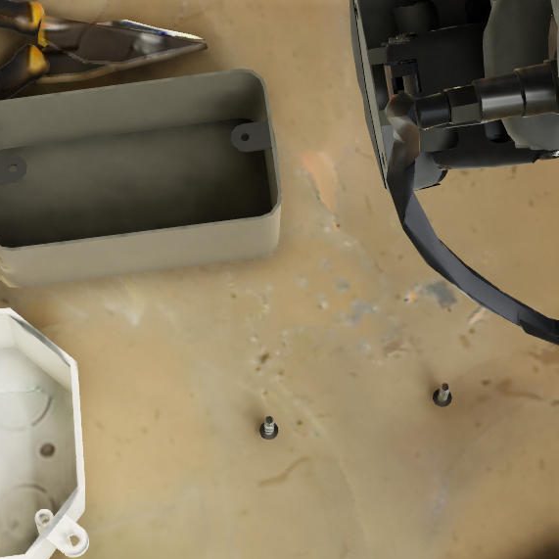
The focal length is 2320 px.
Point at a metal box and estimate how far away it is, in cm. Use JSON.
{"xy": [189, 136], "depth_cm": 84.9}
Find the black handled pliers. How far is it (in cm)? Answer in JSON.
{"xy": [76, 55], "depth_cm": 85.7}
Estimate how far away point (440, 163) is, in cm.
60.0
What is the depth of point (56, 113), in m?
0.827
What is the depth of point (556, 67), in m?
0.481
